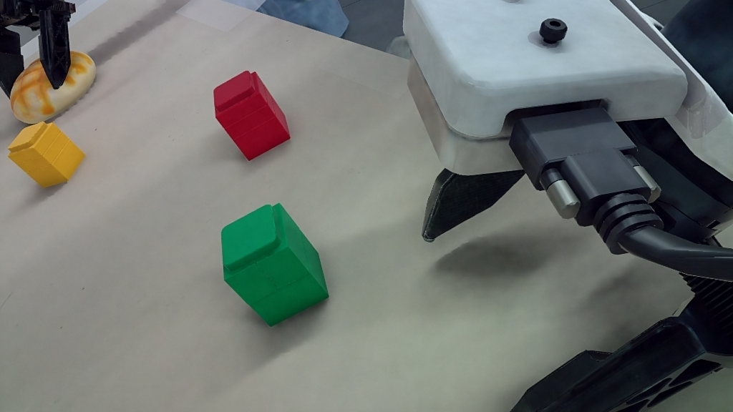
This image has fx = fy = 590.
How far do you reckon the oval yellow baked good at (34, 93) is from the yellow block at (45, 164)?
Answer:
It comes to 6.5 inches.
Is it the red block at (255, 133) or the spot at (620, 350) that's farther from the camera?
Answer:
The more distant is the red block at (255, 133).
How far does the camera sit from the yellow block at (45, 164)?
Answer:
18.9 inches.
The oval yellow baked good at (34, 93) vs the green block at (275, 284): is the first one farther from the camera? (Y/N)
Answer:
Y
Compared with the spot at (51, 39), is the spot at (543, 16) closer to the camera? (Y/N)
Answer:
Y
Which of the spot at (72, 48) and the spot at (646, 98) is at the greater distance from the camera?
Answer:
The more distant is the spot at (72, 48).
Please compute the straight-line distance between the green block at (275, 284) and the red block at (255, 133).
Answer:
5.7 inches
